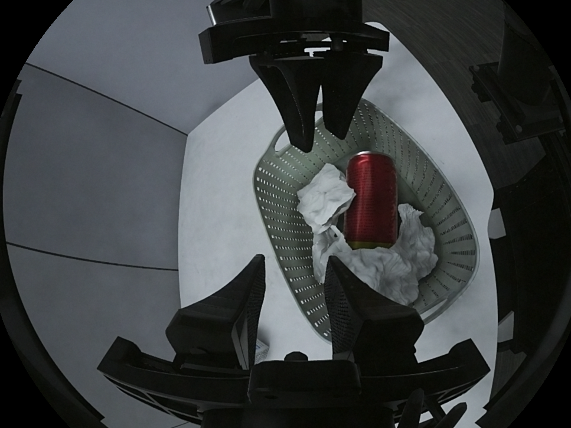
<question>What is the Euclidean distance between the white waste paper seen at (x=313, y=206) and pixel (x=244, y=168)? Give it in centimetres. Just the number.</question>
<answer>19.7</answer>
<question>Compared with pixel (x=244, y=168), is the white waste paper seen at (x=313, y=206) farther from the camera?</question>
<answer>No</answer>
<question>how far away is pixel (x=472, y=120) from pixel (x=209, y=52)
Give it in centimetres. Just the number.</question>
<answer>123.8</answer>
<question>Need the closer of pixel (x=399, y=140) and pixel (x=342, y=165) to the camera.</question>
<answer>pixel (x=399, y=140)</answer>
<question>how far between pixel (x=390, y=208) and pixel (x=310, y=10)
Give it in centimetres. Just the number.</question>
<answer>17.2</answer>
<question>What is the depth value of pixel (x=310, y=10)? Give it in centimetres. Just the number.</question>
<answer>7.1</answer>
<question>How far is pixel (x=472, y=120) from me, looking through this camera? Give it in centimetres. Just the number.</question>
<answer>69.4</answer>
